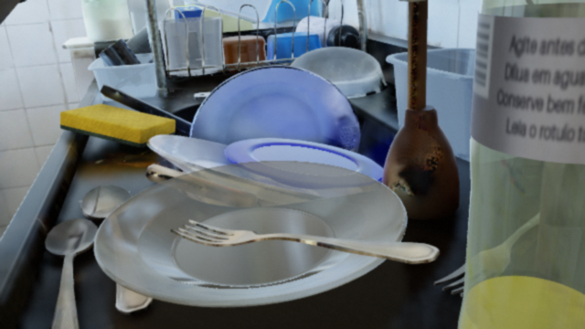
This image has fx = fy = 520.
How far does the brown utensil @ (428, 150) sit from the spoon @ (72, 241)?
Taking depth into account, the spoon @ (72, 241) and the brown utensil @ (428, 150) are 277 millimetres apart.
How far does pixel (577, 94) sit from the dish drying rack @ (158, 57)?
Taking depth into account, the dish drying rack @ (158, 57) and pixel (577, 94) are 785 millimetres apart.
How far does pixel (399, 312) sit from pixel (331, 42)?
Taking depth into account, pixel (331, 42) and pixel (399, 312) are 745 millimetres apart.
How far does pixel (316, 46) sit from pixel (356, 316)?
Taking depth into account, pixel (356, 316) and pixel (316, 46) are 750 millimetres apart.
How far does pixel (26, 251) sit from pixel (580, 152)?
Taking depth into account, pixel (580, 152) and pixel (26, 251) are 341 millimetres apart.
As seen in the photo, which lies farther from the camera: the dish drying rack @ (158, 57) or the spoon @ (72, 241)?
Looking at the dish drying rack @ (158, 57) and the spoon @ (72, 241), the one further back is the dish drying rack.
